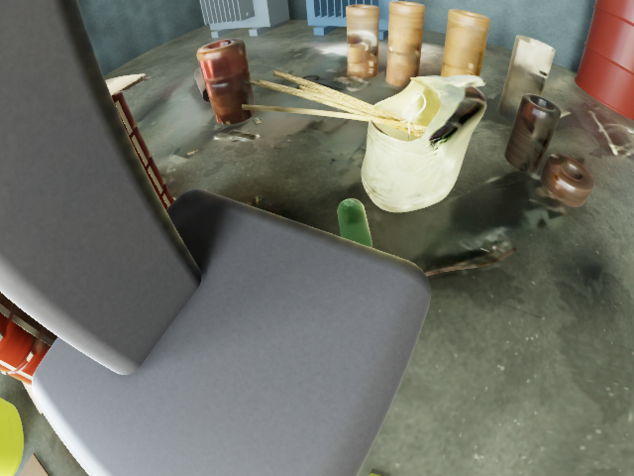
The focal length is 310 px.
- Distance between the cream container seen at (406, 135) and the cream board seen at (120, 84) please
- 28.5 inches.
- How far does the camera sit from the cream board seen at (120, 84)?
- 16.2 inches.
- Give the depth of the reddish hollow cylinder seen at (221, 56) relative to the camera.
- 35.7 inches.
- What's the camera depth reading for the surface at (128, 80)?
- 16.4 inches.
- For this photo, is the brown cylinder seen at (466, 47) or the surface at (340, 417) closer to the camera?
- The surface at (340, 417).
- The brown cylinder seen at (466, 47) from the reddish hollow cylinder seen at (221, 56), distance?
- 34.6 inches.
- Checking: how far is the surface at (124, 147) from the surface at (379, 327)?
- 12.2 inches.
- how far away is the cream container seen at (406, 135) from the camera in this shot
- 32.8 inches.
